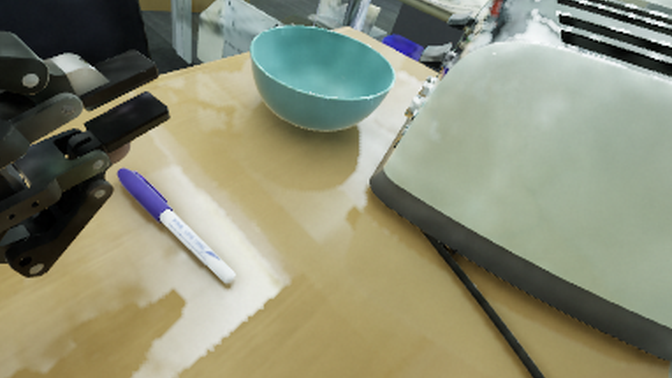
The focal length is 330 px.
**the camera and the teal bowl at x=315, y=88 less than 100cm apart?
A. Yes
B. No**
A. Yes

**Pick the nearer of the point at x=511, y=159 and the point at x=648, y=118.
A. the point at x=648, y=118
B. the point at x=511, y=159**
A. the point at x=648, y=118

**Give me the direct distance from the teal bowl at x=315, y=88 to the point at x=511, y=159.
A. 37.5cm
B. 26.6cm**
B. 26.6cm

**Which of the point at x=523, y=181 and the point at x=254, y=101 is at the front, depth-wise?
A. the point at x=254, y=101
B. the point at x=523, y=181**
B. the point at x=523, y=181

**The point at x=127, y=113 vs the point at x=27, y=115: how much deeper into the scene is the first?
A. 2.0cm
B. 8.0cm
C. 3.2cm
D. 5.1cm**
D. 5.1cm

